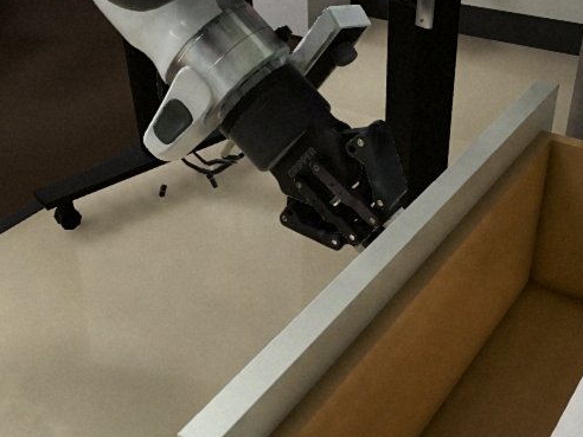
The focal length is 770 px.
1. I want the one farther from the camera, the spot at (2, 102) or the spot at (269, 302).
spot at (2, 102)
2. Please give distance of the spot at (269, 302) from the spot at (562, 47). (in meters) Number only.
1.42
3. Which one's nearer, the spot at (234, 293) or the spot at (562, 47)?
spot at (234, 293)
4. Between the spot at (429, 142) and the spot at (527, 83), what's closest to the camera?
spot at (429, 142)
